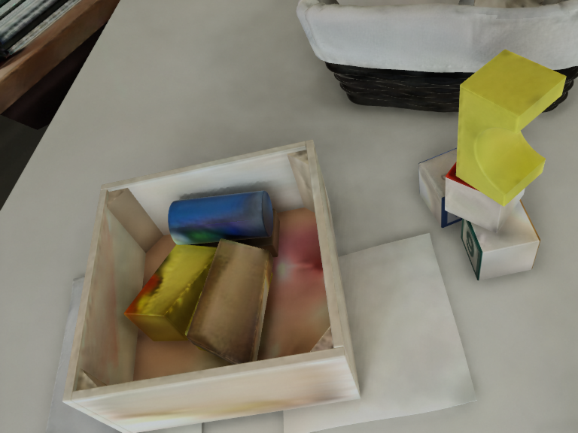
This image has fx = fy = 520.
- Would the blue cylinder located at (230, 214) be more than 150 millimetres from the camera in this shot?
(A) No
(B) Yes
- B
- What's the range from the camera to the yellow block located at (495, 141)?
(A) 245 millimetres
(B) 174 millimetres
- A
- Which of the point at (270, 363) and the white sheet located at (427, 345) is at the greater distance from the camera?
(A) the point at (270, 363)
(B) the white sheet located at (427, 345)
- B
